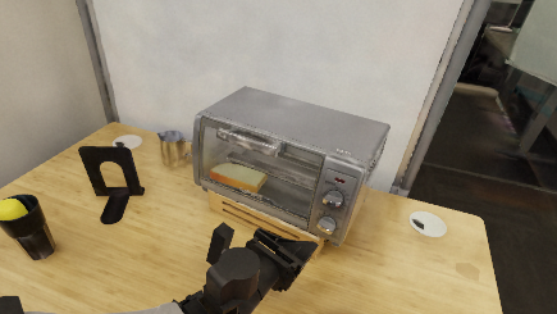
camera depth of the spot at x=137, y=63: 104.5 centimeters
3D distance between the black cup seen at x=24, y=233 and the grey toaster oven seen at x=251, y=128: 48.3 centimeters
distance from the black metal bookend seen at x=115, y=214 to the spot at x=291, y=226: 43.5 centimeters
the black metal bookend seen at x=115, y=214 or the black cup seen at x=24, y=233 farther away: the black metal bookend
